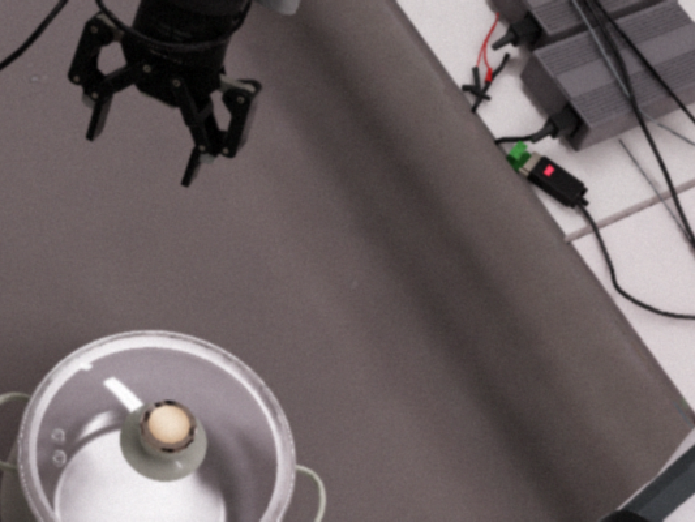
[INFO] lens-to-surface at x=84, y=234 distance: 1.63 m
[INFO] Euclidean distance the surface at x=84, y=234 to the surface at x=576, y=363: 0.53 m
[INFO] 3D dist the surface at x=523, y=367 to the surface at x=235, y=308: 0.31 m
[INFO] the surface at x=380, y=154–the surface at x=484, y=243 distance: 0.15 m
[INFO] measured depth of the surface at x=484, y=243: 1.75 m
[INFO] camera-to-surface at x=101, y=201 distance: 1.66 m
